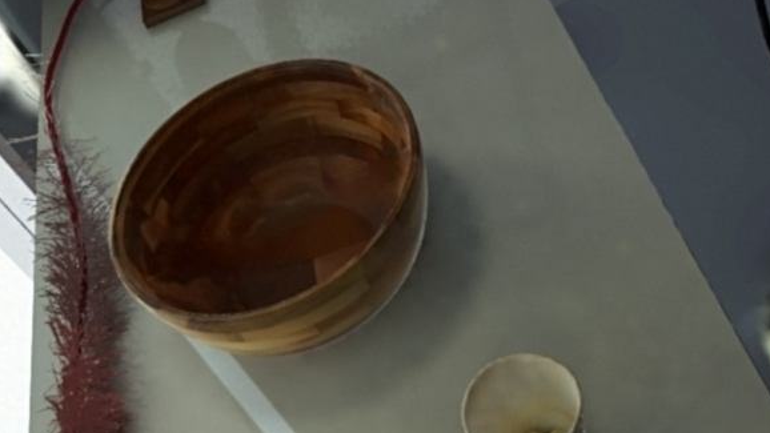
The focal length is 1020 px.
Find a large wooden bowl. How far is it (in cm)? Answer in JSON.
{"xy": [252, 265], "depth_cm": 103.8}
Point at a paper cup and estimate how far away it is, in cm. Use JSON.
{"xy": [553, 388], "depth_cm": 76.3}
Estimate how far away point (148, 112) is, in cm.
128.3
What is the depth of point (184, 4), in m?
1.38
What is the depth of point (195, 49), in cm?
132.8
